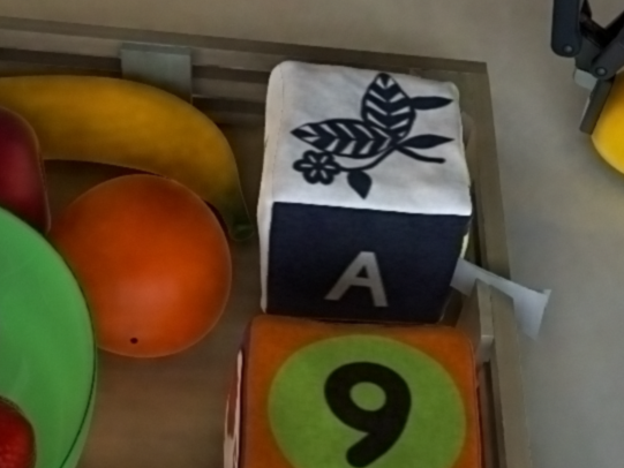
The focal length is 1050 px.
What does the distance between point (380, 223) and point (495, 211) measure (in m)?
0.066

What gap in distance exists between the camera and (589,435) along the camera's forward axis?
1.420ft

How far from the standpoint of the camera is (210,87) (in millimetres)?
494

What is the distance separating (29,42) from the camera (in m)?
0.476

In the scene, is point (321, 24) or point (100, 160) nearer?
point (100, 160)

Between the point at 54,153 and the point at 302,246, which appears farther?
the point at 54,153

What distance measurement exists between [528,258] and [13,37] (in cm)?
25.4

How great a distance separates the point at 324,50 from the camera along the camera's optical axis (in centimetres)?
48.2

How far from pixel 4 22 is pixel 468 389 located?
0.270 m

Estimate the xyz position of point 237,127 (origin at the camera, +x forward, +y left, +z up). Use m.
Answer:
(0.513, 0.036, 0.052)

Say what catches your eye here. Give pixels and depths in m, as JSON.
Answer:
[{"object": "orange fruit", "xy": [153, 297], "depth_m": 0.381}]

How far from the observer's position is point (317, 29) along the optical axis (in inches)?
22.43

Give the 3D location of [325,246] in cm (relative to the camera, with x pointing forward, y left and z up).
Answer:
(40.4, -0.5, -0.5)

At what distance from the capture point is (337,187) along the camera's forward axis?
39.0 cm

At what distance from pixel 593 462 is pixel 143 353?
0.187 metres

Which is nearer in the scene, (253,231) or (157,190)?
(157,190)

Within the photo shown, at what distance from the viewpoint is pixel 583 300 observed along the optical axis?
1.557ft

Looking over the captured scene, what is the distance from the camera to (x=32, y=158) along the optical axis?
415 millimetres
